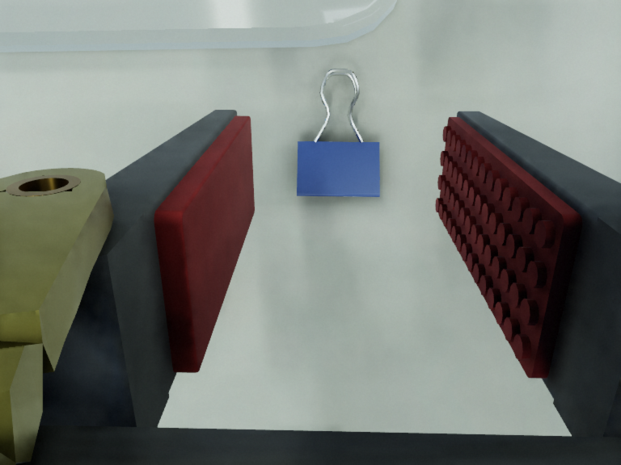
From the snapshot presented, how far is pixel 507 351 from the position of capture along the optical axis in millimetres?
200

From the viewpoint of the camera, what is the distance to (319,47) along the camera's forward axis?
0.18 meters

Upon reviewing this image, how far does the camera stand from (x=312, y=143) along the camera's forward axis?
0.18m

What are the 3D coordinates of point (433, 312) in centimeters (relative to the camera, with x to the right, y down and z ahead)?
(4.7, 3.0, 19.7)

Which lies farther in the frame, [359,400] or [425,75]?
[359,400]

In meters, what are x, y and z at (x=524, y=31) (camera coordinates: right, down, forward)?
(0.072, -0.068, 0.174)

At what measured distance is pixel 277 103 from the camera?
182 mm

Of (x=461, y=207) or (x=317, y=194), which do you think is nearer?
(x=461, y=207)

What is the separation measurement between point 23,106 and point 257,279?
10.4 cm

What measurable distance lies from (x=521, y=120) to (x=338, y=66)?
0.07 meters

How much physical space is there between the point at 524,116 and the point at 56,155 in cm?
16.8

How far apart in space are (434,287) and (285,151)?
7.6 centimetres

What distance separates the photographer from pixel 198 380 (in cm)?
20.6

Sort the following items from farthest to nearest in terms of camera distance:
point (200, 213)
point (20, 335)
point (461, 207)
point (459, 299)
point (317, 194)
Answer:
point (459, 299)
point (317, 194)
point (461, 207)
point (200, 213)
point (20, 335)

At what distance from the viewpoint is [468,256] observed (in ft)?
0.28

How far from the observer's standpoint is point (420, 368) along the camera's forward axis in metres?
0.20

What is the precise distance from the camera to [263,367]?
204 millimetres
